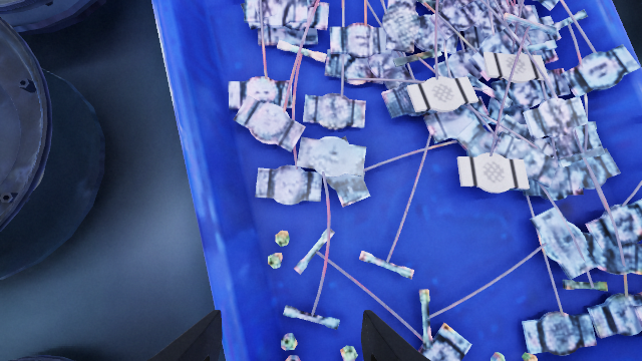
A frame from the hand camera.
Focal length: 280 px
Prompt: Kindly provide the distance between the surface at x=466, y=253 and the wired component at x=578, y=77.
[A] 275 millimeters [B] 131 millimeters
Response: B

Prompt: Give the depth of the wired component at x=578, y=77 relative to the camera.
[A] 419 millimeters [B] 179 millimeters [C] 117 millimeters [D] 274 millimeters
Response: B

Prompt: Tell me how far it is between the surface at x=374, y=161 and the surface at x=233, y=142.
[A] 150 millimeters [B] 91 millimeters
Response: B

